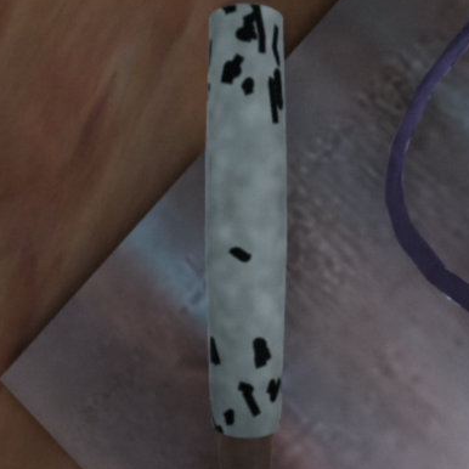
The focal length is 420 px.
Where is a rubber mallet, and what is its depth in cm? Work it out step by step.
Position in the image: (237, 232)
Opposite edges: (206, 306), (284, 306)
Apparent size = 284 − 206 = 78 px
Actual size ≈ 2.8 cm
Distance = focal length × actual size ÷ apparent size = 420 × 2.8 ÷ 78 = 15.1 cm
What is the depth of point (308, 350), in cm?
21.0
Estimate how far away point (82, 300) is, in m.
0.227
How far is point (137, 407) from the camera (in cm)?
22.5
